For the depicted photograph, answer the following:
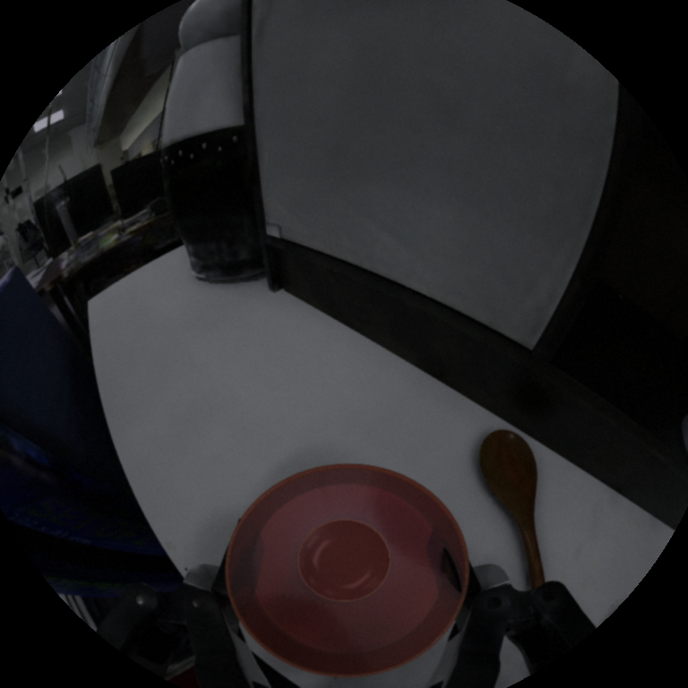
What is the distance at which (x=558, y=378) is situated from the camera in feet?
0.438

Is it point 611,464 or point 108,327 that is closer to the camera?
point 611,464

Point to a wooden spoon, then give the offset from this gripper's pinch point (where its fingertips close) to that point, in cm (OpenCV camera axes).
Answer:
[501,474], offset (11.6, 1.9, 6.1)

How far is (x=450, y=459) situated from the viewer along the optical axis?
173 mm

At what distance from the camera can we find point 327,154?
0.524 feet

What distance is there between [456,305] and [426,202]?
69 millimetres

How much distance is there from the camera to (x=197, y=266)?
34.7 cm

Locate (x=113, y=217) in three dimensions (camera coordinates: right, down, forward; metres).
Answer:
(-1.291, -0.710, 0.938)

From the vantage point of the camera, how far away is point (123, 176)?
0.811m

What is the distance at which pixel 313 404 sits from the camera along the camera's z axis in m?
0.210

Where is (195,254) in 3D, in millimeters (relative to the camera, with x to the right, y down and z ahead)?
(-220, -132, 331)

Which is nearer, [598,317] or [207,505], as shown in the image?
[207,505]

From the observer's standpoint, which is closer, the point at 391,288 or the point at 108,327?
the point at 391,288

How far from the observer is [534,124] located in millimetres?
68

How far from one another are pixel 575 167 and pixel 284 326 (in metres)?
0.281

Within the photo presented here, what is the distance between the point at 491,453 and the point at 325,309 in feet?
0.718

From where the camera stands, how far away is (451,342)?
0.194m

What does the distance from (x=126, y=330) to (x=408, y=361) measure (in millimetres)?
372
